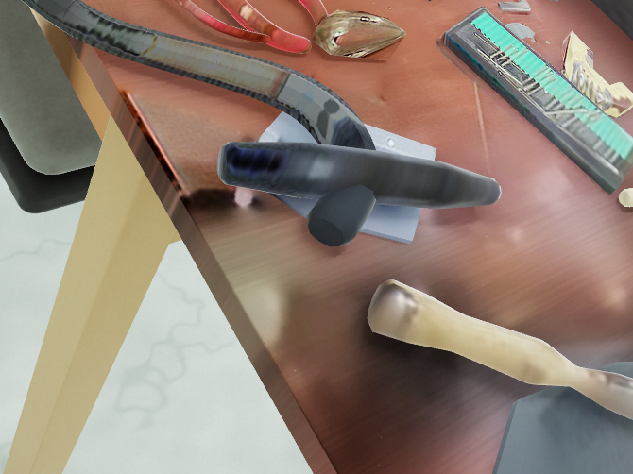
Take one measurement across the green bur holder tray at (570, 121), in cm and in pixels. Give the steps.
Actual size ≈ 15.3 cm
Edge pixels: (460, 20), (628, 172)
Apparent size = √((628 − 460)² + (172 − 20)²) = 227 px
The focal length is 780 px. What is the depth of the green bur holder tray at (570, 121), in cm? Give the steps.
Depth = focal length × actual size ÷ apparent size = 780 × 15.3 ÷ 227 = 52.6 cm
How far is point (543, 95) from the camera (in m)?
0.533
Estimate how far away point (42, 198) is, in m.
1.067
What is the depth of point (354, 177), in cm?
37.9
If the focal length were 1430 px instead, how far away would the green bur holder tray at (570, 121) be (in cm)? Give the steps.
Depth = focal length × actual size ÷ apparent size = 1430 × 15.3 ÷ 227 = 96.4 cm
